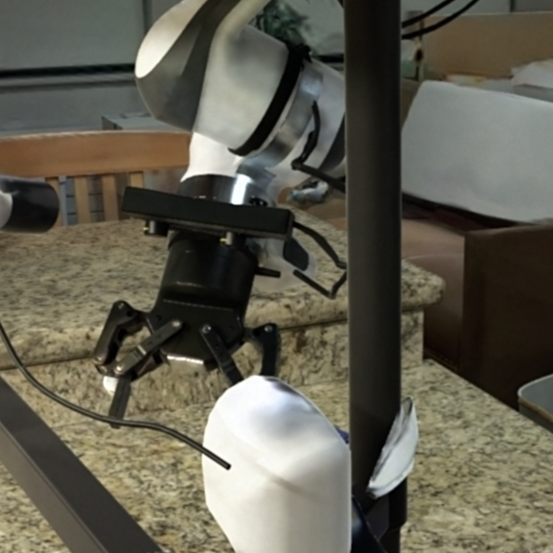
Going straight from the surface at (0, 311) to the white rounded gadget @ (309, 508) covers 101.0 cm.
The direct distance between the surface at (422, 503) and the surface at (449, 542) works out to 8.6 cm.
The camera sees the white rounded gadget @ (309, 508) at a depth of 56.3 cm.
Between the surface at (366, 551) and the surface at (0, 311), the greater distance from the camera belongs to the surface at (0, 311).
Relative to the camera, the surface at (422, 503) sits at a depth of 126.0 cm.
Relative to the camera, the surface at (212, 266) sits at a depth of 105.6 cm.
